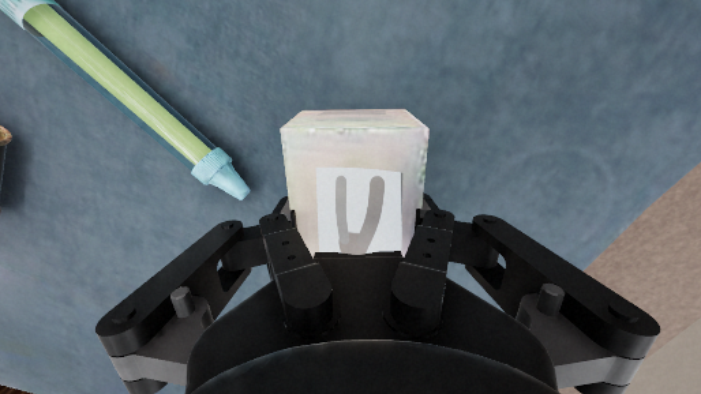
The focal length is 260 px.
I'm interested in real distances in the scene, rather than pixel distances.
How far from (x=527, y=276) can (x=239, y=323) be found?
86 mm

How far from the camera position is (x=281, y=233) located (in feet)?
0.303

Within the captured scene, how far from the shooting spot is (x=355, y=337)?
61mm

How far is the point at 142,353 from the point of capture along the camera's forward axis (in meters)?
0.063

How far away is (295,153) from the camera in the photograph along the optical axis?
0.374 feet

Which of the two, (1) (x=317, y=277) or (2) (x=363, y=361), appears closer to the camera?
(2) (x=363, y=361)

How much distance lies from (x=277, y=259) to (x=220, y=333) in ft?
0.078

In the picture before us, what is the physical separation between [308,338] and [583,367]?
0.064 meters

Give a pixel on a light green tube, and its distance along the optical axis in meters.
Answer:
(83, 52), 0.165 meters

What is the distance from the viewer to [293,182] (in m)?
0.119

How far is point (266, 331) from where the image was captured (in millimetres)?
62

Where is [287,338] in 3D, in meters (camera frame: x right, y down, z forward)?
(-0.015, 0.033, 0.060)

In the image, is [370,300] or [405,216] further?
[405,216]

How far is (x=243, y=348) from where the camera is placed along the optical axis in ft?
0.191

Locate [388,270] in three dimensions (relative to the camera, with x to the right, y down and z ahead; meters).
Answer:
(0.011, 0.023, 0.083)

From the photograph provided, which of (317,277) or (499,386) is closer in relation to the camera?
(499,386)

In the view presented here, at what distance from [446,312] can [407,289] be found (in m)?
0.014

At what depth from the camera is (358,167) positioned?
11.6 centimetres
